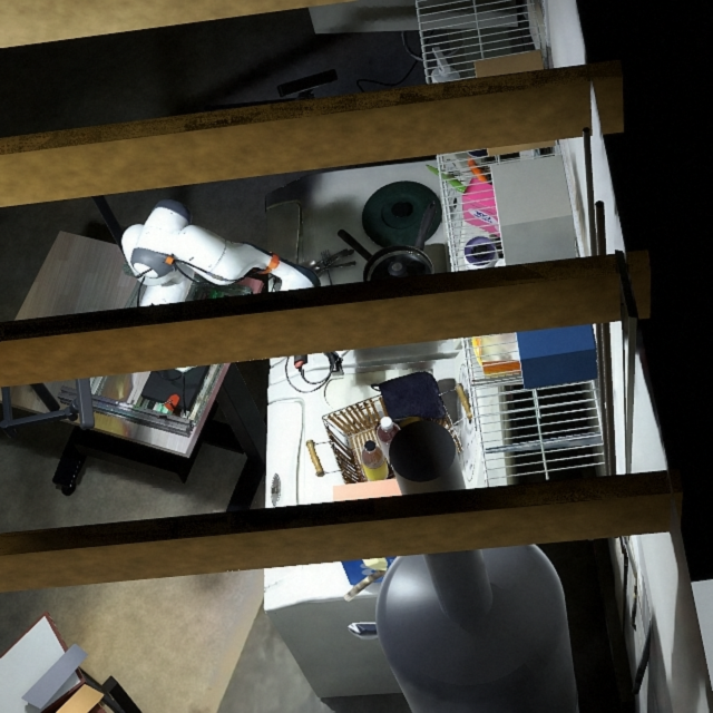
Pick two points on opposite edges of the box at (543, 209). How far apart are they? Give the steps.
Physical size ~ 16.9 cm
Edge pixels: (498, 216), (571, 205)
Size in the image = sqrt((571 - 498)**2 + (216 - 205)**2) = 74 px
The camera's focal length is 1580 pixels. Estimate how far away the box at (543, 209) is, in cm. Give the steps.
Depth = focal length * physical size / size in the image = 1580 * 16.9 / 74 = 360.8 cm
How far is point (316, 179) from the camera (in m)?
4.859
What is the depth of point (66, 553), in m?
2.603
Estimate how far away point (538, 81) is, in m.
2.872
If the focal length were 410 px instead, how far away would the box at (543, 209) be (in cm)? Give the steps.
Depth = focal length * physical size / size in the image = 410 * 16.9 / 74 = 93.6 cm
